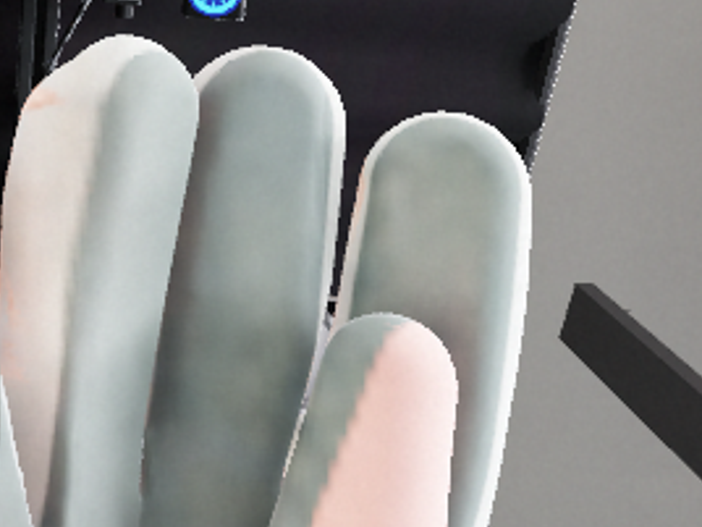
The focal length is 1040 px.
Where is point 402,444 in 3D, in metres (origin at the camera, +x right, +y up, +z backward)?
(0.006, -0.024, -0.142)

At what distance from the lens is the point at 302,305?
160mm

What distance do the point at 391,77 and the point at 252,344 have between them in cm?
120.5

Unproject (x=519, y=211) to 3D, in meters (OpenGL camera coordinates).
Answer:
(0.024, 0.008, -0.161)

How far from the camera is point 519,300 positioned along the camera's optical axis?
16.5cm

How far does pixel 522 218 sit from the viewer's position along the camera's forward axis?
16.2 cm

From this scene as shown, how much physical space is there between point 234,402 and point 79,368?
3.1 cm

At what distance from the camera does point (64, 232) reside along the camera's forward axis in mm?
135

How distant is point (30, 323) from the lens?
0.449 feet

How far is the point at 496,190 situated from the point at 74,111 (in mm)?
63

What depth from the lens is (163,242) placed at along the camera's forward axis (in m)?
0.148

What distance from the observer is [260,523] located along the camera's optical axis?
0.160 meters

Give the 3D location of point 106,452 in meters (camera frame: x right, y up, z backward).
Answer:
(-0.034, -0.026, -0.141)

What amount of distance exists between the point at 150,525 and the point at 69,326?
36 mm

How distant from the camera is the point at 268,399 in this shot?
16.1 centimetres

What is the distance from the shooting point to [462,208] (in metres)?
0.159
